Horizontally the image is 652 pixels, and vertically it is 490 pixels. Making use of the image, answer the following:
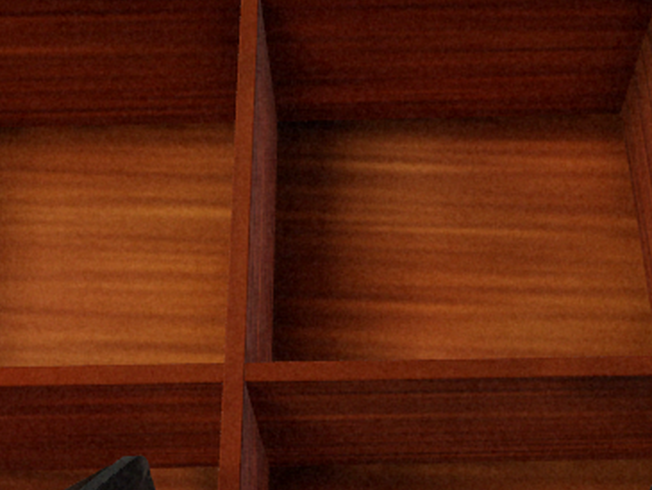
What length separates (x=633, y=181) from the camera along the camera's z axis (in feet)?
0.799

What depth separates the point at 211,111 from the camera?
0.834 feet

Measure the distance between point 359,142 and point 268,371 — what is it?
91 millimetres

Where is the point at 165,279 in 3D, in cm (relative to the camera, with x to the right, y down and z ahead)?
(-3.5, 0.8, 24.1)

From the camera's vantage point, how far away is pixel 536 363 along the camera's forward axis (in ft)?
0.583

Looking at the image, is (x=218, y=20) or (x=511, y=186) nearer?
(x=218, y=20)

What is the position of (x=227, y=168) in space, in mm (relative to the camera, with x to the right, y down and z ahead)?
(-23, -18, 254)

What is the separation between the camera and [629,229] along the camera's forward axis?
24.2cm

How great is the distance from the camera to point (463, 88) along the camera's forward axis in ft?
0.809

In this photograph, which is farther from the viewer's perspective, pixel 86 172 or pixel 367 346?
pixel 86 172

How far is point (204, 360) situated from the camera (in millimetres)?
231

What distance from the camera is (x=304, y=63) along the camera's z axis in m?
0.239

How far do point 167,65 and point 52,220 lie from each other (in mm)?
44

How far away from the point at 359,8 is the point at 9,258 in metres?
0.095

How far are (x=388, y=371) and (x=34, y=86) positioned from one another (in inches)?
4.56

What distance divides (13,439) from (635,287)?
132 mm

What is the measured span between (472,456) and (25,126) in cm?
13.0

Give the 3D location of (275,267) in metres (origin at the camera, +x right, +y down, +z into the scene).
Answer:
(-0.011, 0.005, 0.241)

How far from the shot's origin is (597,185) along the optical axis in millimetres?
248

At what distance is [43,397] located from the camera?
0.604 feet

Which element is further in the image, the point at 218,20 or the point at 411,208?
the point at 411,208
